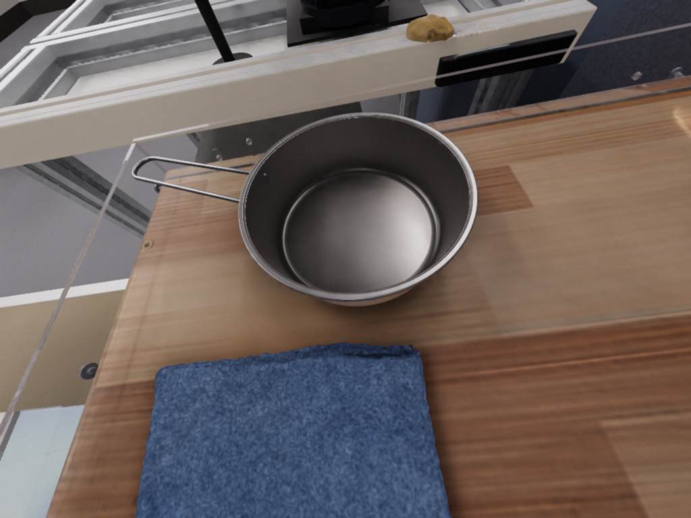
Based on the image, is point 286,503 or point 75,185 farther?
point 75,185

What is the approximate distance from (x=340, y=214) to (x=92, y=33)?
1.615 ft

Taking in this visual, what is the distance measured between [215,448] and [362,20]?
0.330 m

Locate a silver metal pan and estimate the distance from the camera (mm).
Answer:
(407, 183), 133 mm

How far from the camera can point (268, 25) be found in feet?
1.071

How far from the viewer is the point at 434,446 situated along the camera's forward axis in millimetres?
76

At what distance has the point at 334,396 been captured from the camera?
0.276ft

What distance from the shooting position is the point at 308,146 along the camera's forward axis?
0.407ft

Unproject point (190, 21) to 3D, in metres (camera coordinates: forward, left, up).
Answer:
(0.313, 0.213, 0.328)

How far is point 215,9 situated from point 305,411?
18.87 inches

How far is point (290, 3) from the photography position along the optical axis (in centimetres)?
26.5

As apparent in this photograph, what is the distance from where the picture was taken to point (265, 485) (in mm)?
77

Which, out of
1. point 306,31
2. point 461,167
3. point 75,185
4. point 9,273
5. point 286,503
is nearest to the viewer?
point 286,503

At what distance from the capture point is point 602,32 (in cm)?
24.9

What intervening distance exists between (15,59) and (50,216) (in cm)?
103.4

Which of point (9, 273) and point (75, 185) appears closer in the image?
point (75, 185)

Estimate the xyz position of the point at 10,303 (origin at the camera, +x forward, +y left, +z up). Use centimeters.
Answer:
(22.8, 33.5, -4.5)

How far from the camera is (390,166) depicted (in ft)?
0.444
